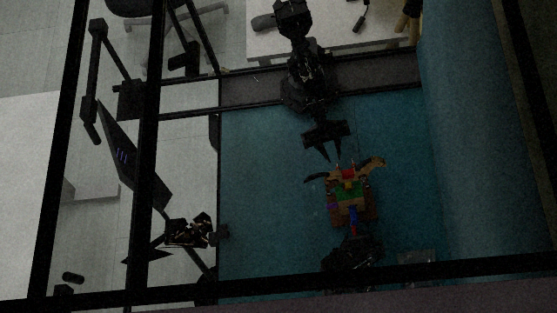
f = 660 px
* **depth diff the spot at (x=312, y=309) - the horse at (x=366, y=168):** -3 feet.
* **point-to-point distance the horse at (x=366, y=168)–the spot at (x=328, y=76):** 2 feet.
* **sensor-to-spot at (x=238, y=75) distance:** 8 feet.
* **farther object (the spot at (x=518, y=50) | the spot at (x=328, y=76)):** The spot at (x=328, y=76).
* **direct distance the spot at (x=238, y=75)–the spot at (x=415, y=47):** 2 feet.
